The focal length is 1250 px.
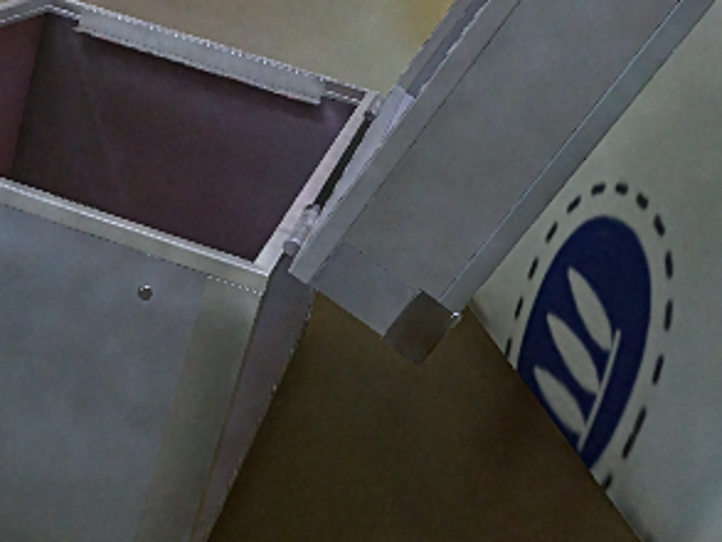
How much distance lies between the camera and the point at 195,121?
0.56 metres

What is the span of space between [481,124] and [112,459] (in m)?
0.13

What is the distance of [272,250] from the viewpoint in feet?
1.06

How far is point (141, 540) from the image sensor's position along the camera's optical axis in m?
0.33

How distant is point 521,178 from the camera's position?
0.29m

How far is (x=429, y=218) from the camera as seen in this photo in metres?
0.30

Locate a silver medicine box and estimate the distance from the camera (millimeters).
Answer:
(62, 203), 308 millimeters

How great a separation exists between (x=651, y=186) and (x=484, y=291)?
0.507ft

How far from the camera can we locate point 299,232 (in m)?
0.33

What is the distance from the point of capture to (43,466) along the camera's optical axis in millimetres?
332

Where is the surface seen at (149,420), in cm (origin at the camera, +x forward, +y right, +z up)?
(32.3, -5.5, -3.9)

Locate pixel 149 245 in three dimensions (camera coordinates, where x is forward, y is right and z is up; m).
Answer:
(0.307, -0.052, 0.006)

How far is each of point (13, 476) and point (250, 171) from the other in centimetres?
25.1

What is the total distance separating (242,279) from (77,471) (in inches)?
2.89

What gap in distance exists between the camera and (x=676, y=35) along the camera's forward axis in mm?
279
